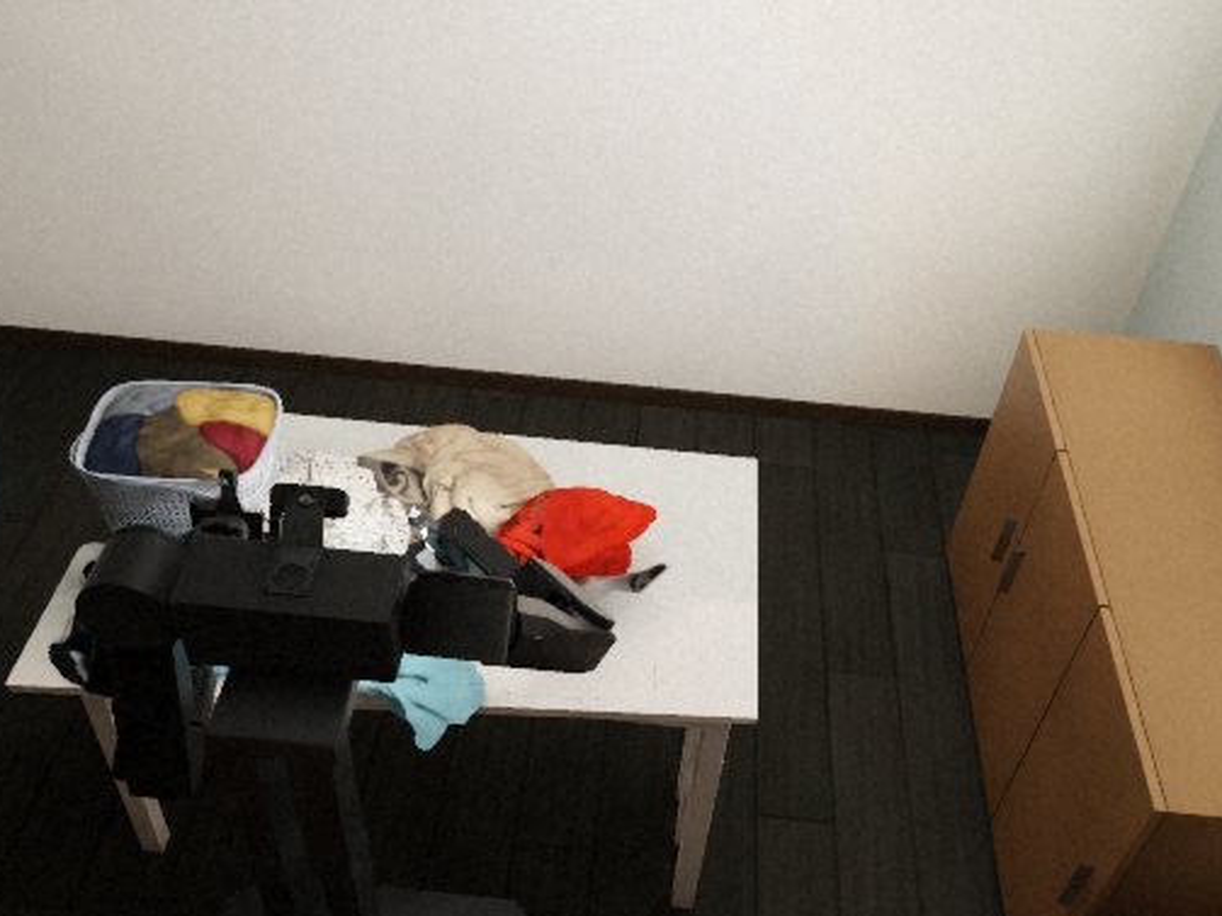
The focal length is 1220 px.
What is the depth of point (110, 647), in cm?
153.8
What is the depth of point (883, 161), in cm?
322.3
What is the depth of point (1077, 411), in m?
2.66
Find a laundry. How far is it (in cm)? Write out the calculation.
Position in the image: (190, 433)
Edges: (94, 432), (269, 432)
Size in pixels = 269 - 94 = 175 px
Actual size ≈ 30.7 cm
Distance from the camera = focal length × actual size / size in pixels = 1220 × 30.7 / 175 = 214.0 cm
